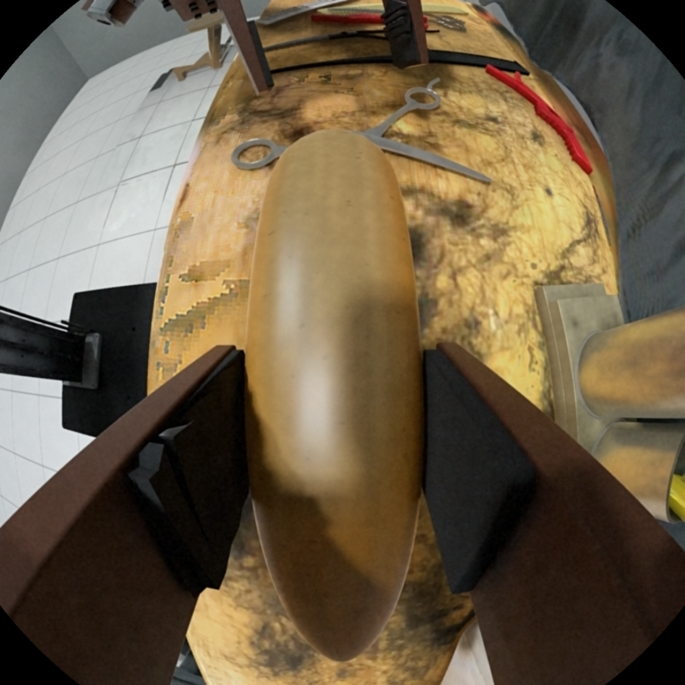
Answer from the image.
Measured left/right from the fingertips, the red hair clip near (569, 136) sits 6.4 inches right.
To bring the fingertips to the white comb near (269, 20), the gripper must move 2.9 inches left, 11.6 inches up and 8.3 inches forward.
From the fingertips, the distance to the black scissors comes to 11.4 inches.
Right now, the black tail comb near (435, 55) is 10.6 inches from the gripper tips.
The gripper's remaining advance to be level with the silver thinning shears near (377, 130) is 4.4 inches.
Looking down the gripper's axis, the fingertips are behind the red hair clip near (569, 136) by 4.8 inches.
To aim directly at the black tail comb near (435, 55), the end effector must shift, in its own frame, up.
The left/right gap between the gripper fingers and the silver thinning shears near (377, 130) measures 0.8 inches right.
